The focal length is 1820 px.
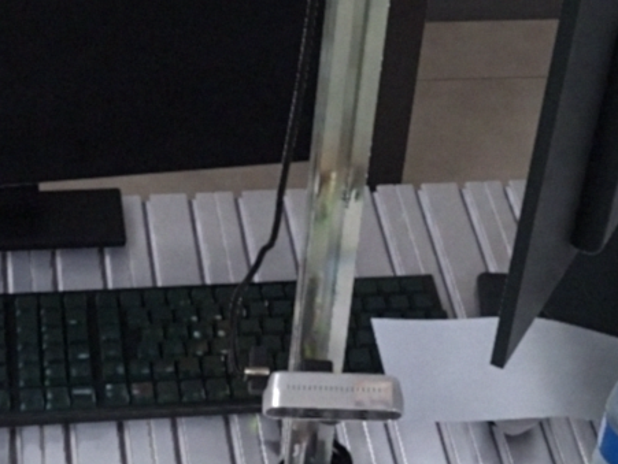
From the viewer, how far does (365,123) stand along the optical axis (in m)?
1.074

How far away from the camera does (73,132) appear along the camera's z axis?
1438mm

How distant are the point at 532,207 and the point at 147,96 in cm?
37.7

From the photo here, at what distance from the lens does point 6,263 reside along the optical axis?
1.495 m

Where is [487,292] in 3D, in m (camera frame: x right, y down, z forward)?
(0.142, 0.048, 1.458)

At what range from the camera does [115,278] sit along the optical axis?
4.862 ft

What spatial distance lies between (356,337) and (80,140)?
26.9 cm

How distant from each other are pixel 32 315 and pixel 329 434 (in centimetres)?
29.2

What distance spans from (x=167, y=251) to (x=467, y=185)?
0.281 meters

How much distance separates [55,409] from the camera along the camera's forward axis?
4.429 feet

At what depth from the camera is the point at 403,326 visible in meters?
1.381

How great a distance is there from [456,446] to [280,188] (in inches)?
13.57

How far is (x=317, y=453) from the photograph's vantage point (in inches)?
49.62

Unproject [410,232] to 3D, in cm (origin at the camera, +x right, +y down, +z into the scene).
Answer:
(8.7, 0.0, 155.6)

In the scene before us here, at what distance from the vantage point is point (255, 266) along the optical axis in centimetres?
115.3

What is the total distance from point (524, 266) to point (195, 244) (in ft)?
1.290

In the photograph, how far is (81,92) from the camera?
1.415 metres

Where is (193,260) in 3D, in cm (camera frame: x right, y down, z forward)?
(-9.5, 2.4, 150.6)
